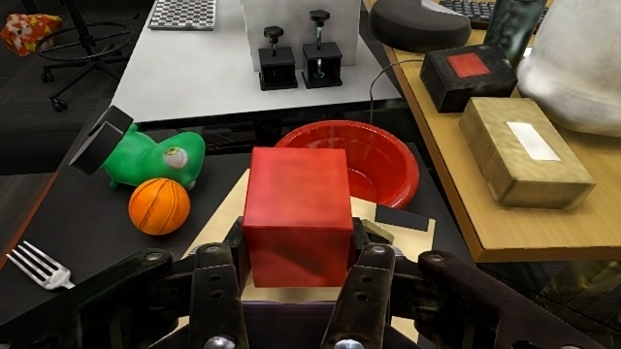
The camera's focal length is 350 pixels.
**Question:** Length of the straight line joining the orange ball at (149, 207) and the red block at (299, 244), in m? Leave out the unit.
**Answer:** 0.264

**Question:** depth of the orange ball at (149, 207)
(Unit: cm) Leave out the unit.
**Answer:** 35.9

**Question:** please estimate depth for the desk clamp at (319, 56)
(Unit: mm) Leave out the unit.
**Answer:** 772

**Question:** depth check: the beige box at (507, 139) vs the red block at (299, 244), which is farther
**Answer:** beige box

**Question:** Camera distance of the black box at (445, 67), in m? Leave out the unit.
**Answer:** 0.540

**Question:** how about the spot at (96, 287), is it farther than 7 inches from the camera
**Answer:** No

